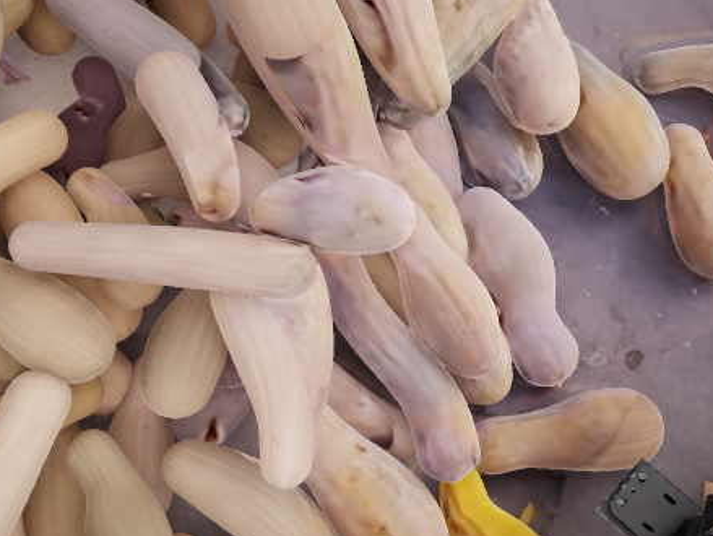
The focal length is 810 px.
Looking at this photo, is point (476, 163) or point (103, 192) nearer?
point (103, 192)

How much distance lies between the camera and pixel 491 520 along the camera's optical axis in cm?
111.1

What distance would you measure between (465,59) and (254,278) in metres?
0.535

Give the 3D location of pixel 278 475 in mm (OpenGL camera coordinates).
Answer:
(-95, -252, -989)

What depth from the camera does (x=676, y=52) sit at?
1.455m

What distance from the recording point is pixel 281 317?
1010 millimetres

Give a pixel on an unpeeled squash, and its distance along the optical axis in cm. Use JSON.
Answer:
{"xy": [371, 515], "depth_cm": 106.7}

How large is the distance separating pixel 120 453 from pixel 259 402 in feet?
0.863

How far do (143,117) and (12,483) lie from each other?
0.668 m

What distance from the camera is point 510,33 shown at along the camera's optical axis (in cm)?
134.5

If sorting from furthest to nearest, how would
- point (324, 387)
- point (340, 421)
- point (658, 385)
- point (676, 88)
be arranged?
point (676, 88), point (658, 385), point (340, 421), point (324, 387)

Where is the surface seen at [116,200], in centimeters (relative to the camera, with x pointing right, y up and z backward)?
(-34.7, 9.7, -119.6)

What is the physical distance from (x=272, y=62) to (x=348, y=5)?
15.0 cm

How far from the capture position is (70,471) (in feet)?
3.787

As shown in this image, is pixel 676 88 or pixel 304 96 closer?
pixel 304 96

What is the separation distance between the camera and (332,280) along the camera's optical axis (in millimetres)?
1171

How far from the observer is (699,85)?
1.472 m

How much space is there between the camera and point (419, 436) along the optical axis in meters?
1.112
